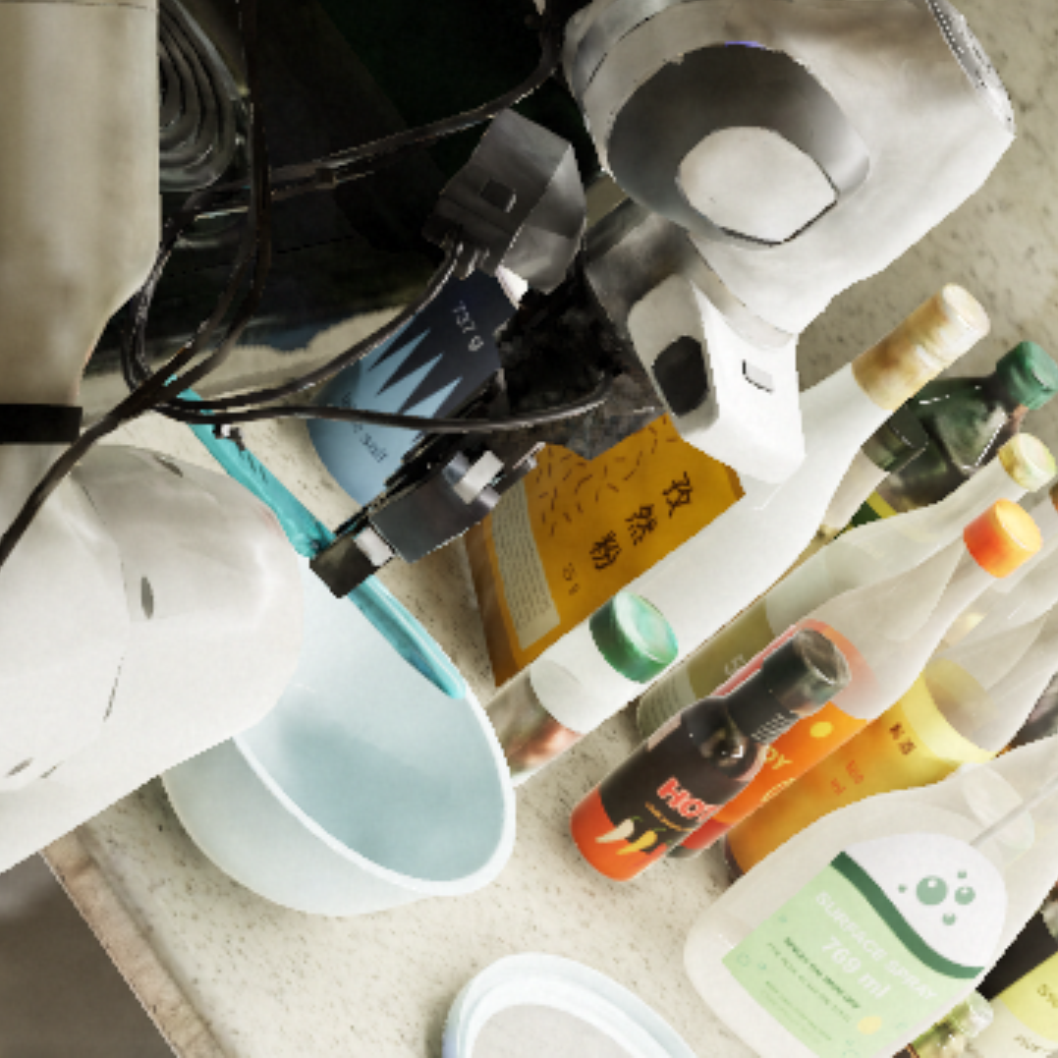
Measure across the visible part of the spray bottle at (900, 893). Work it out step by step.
True span: about 10.3 cm
Edge pixels: (834, 810), (975, 987)
Apparent span = sqrt((975 - 834)^2 + (987 - 810)^2) = 226 px
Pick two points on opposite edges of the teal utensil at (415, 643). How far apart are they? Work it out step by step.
True span: about 6.6 cm
Edge pixels: (358, 586), (465, 693)
Apparent span = sqrt((465 - 358)^2 + (693 - 586)^2) = 151 px
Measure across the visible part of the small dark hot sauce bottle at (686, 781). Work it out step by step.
True span: about 4.6 cm
Edge pixels: (650, 737), (713, 813)
Apparent span = sqrt((713 - 650)^2 + (813 - 737)^2) = 99 px
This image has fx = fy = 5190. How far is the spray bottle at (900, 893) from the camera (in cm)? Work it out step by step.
Distance = focal length * true span / apparent span = 5190 * 10.3 / 226 = 236.5 cm
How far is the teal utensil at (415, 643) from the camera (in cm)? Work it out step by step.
Distance = focal length * true span / apparent span = 5190 * 6.6 / 151 = 226.8 cm
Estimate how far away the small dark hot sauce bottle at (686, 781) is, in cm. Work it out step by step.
Distance = focal length * true span / apparent span = 5190 * 4.6 / 99 = 241.2 cm
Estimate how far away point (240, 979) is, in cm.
220.7
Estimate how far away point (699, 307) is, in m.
2.082
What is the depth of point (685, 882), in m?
2.491
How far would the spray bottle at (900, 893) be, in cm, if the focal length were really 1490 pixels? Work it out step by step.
Distance = focal length * true span / apparent span = 1490 * 10.3 / 226 = 67.9 cm
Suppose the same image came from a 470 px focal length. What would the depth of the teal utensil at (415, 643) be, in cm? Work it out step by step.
Distance = focal length * true span / apparent span = 470 * 6.6 / 151 = 20.5 cm
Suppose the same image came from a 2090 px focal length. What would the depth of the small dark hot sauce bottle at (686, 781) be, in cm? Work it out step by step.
Distance = focal length * true span / apparent span = 2090 * 4.6 / 99 = 97.1 cm
